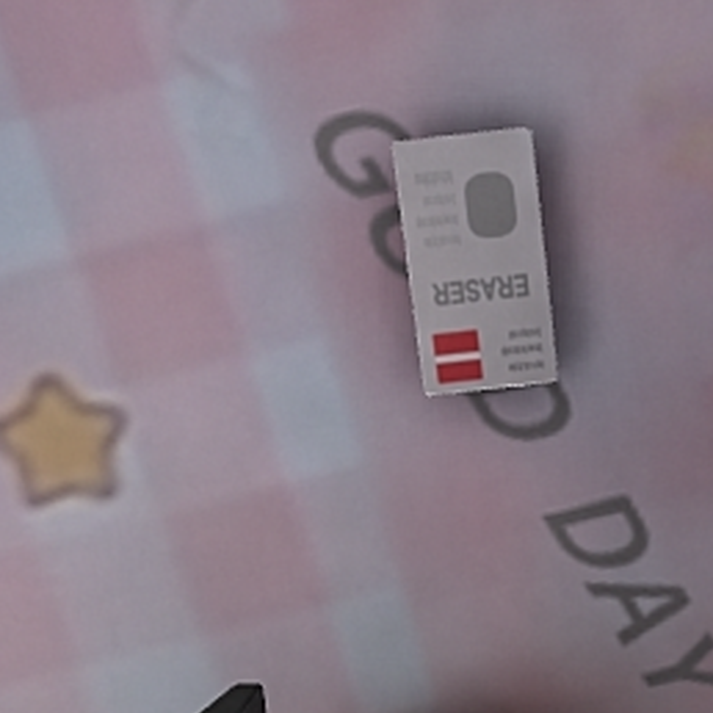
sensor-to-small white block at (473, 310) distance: 0.176 meters
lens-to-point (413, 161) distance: 0.174 meters
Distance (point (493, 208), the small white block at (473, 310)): 0.019 meters
